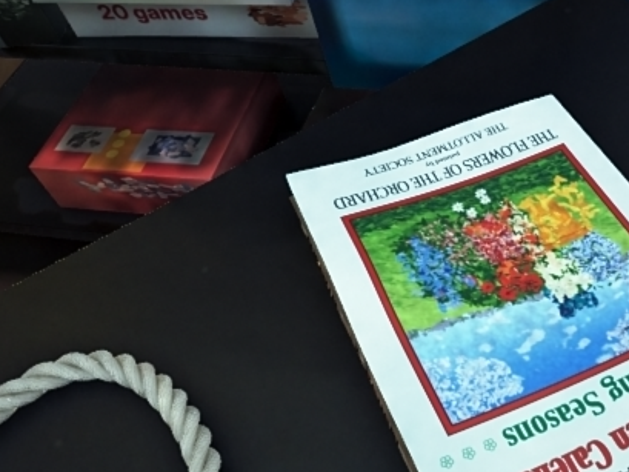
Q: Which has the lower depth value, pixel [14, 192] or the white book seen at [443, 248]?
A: white book seen at [443, 248]
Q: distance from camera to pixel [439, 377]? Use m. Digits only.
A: 0.247
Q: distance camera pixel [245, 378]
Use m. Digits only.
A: 0.291
